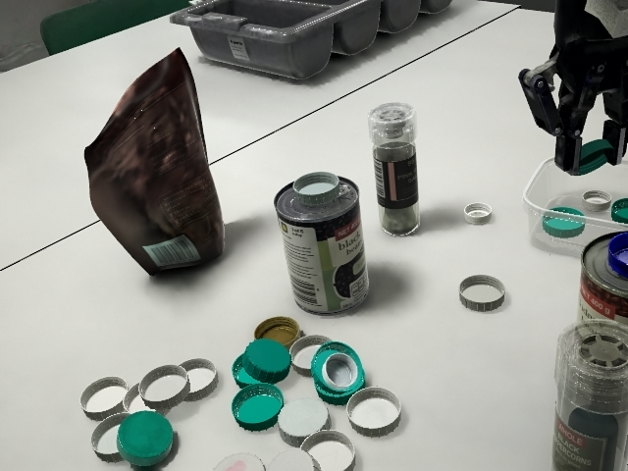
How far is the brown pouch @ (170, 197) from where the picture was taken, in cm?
~67.3 centimetres.
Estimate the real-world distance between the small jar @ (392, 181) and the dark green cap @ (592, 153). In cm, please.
~18.4 centimetres.
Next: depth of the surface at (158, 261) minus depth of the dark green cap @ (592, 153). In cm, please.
~11.1 centimetres.
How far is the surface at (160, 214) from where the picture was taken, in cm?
~67.0 centimetres.
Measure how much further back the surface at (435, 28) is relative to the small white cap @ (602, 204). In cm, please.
~56.7 centimetres.
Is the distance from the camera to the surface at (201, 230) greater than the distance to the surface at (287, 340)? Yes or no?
Yes.
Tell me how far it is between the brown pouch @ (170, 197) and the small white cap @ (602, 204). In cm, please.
~43.7 centimetres.
